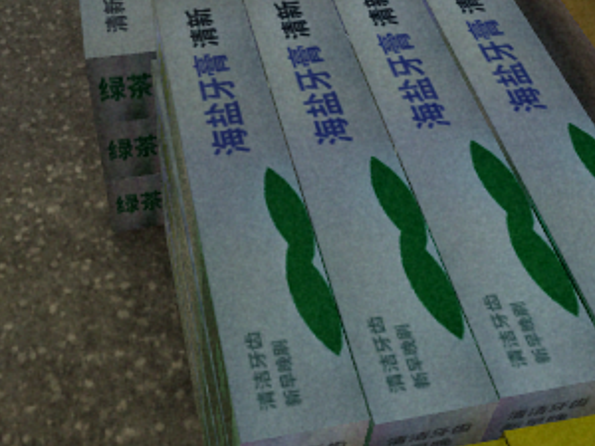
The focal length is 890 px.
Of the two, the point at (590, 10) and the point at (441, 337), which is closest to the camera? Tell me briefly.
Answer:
The point at (441, 337), it seems.
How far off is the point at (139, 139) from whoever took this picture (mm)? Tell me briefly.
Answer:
Depth: 490 mm.
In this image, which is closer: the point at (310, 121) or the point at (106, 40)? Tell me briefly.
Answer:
Looks like the point at (310, 121).
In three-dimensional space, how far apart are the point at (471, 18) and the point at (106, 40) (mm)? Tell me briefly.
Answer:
Just about 181 mm.
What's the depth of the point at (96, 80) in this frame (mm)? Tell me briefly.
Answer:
Somewhere near 446 mm.
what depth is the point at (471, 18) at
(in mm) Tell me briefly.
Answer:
The depth is 394 mm.
